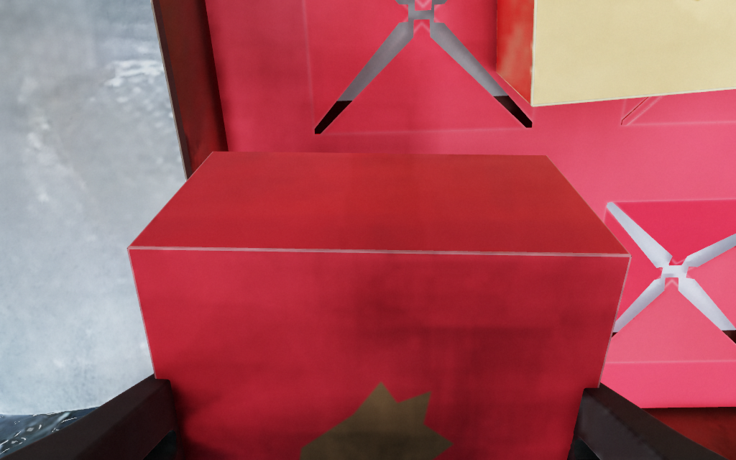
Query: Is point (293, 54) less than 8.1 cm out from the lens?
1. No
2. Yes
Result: 1.
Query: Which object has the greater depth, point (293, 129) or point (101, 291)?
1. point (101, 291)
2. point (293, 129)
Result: 1.
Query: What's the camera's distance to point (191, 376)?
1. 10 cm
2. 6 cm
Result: 1.
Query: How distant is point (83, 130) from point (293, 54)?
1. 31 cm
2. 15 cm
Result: 2.
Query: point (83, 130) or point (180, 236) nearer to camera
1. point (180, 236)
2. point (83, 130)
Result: 1.
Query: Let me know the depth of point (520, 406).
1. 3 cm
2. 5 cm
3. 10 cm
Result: 3.
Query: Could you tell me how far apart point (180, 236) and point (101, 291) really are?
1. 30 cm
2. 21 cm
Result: 2.
